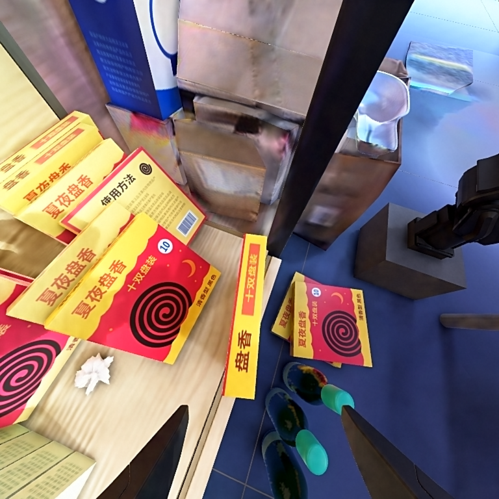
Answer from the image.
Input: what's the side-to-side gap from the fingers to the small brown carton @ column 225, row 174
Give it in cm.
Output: left: 4.2 centimetres
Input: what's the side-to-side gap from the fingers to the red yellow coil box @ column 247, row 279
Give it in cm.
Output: left: 1.0 centimetres
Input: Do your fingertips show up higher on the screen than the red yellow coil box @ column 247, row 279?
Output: no
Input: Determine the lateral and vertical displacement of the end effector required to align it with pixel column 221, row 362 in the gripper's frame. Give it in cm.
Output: left: 4.6 centimetres, then down: 7.3 centimetres
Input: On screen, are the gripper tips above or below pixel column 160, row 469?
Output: above
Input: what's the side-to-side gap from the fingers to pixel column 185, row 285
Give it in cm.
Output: left: 9.2 centimetres
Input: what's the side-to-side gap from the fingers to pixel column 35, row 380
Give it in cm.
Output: left: 24.6 centimetres
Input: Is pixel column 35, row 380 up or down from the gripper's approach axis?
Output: down
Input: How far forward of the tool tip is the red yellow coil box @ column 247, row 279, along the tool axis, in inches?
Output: 2.7 inches
